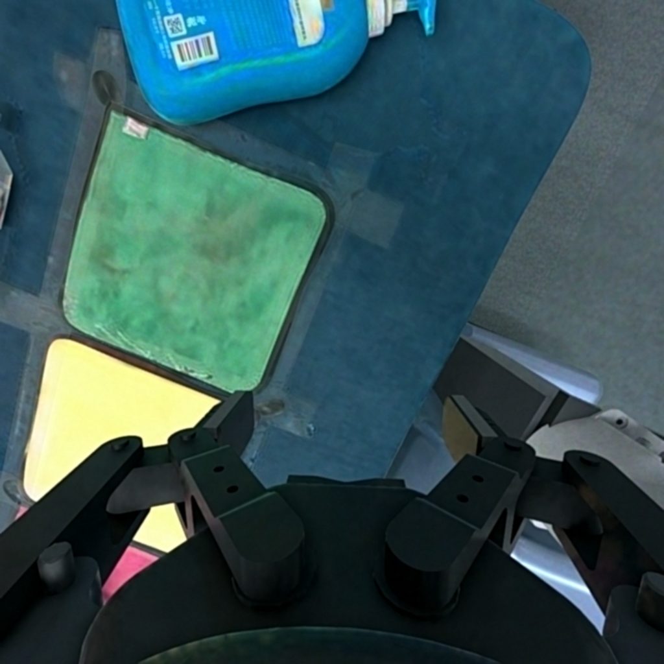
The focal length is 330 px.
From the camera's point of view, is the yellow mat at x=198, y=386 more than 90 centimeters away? no
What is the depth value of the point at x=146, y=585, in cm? Approximately 5.7 centimeters.
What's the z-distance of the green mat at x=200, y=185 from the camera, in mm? The camera is 385 millimeters from the green mat at x=200, y=185.
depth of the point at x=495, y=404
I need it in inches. Looks like 20.4 inches.
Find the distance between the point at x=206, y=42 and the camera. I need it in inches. Close to 11.5 inches.
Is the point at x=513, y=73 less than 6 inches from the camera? no
